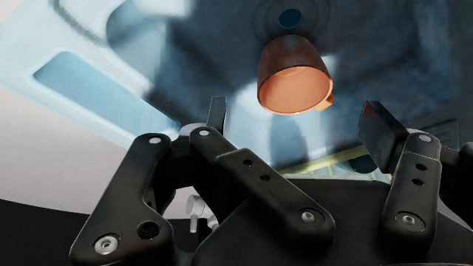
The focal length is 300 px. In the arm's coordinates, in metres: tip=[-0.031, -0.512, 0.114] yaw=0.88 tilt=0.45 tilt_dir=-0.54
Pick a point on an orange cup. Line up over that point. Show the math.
Orange cup: at (307, 88)
Going straight down, the gripper lands at: (272, 8)
Offset right in the picture ≈ 0.035 m
Offset up in the picture ≈ -0.060 m
Picture right, in the arm's axes = (cos(yaw), sin(yaw)) = (cos(0.88), sin(0.88)) = (0.637, 0.771)
Picture up, in the arm's axes = (-sin(yaw), cos(yaw)) = (-0.771, 0.637)
Move = offset right · picture right + offset up · picture up = 0.035 · (0.637, 0.771) + (-0.060) · (-0.771, 0.637) = (0.069, -0.011) m
New position = tip + move = (-0.031, -0.512) + (0.069, -0.011) = (0.038, -0.523) m
Length of the move = √(0.069² + (-0.011)²) = 0.070 m
Lined up already (within 0.02 m)? 0.070 ≥ 0.02, so no
